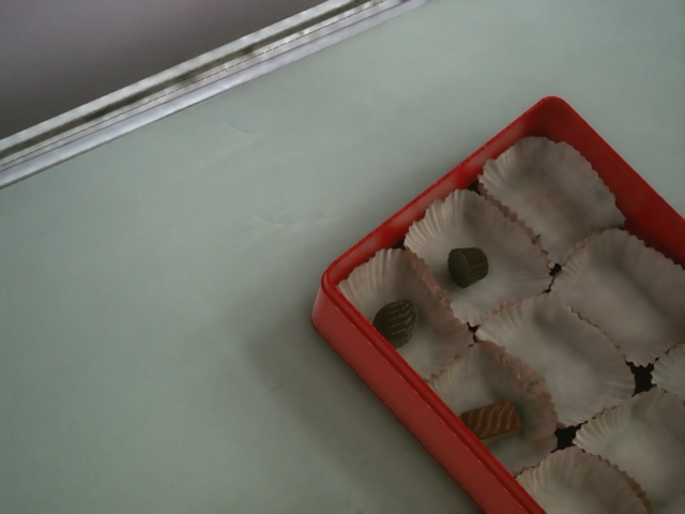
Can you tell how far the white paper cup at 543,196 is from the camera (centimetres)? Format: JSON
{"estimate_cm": 115.4}
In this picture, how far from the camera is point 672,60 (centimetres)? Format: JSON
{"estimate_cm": 121.2}
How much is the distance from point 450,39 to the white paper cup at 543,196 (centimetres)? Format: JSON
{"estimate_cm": 12.7}
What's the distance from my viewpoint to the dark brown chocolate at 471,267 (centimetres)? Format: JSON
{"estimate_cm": 110.0}
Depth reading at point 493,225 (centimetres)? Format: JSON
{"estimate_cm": 113.3}
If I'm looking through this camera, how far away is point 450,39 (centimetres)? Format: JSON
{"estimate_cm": 119.6}
